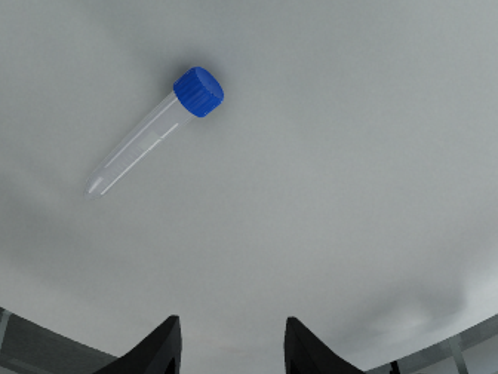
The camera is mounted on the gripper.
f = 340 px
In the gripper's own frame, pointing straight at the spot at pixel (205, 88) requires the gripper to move up.
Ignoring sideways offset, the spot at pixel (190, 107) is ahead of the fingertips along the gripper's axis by 2.2in.
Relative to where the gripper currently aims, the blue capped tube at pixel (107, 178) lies 2.7in left and 1.3in up.
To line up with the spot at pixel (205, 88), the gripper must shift left.
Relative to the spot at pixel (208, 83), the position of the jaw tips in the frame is lower.
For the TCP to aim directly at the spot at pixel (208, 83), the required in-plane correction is 0.4in left and 3.1in up.
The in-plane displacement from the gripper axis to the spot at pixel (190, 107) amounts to 0.7in left and 2.7in up.
